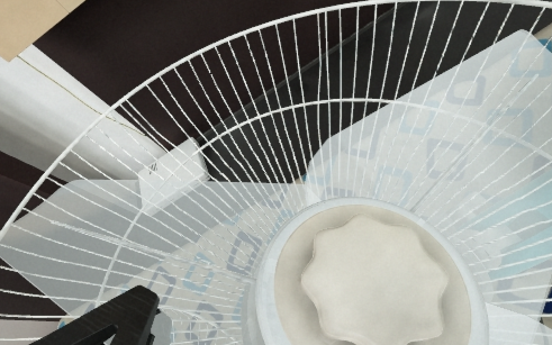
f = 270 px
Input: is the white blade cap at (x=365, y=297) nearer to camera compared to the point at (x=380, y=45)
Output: yes
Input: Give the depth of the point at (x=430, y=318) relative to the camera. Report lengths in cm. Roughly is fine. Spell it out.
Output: seven centimetres
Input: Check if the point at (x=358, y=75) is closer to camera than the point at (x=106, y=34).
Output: no
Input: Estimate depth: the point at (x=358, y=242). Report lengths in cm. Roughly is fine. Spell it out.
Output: eight centimetres
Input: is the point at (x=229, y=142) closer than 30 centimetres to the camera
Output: no
